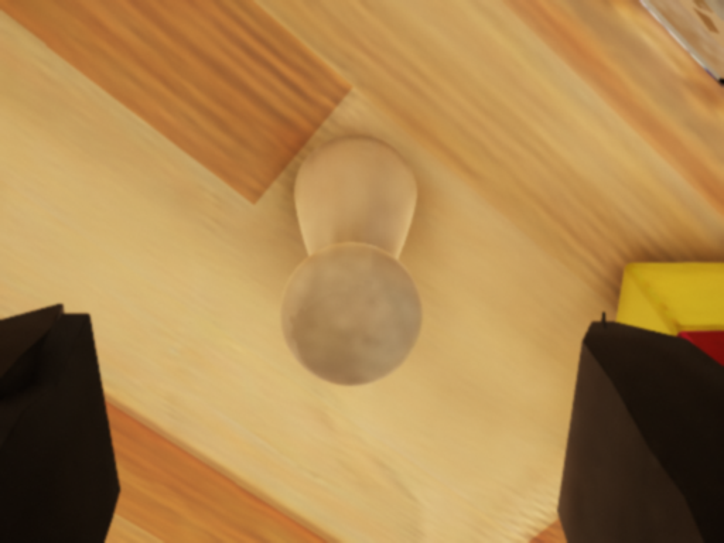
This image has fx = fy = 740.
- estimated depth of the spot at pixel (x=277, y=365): 7 inches
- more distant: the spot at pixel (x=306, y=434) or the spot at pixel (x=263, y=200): the spot at pixel (x=306, y=434)
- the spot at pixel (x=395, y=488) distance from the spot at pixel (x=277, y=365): 2 inches
